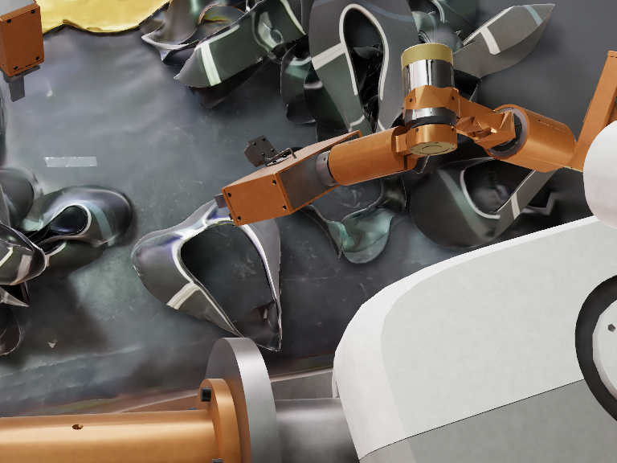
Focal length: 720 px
Operator: Give me the range from the camera to pixel (177, 281).
Robot: 94.7 centimeters
Operator: Give me the range from the camera to pixel (406, 227).
Robot: 107.8 centimeters
Operator: Give me the range from the camera to pixel (283, 340).
Robot: 99.2 centimeters
Operator: Give me the range from the camera to pixel (133, 197).
Robot: 106.1 centimeters
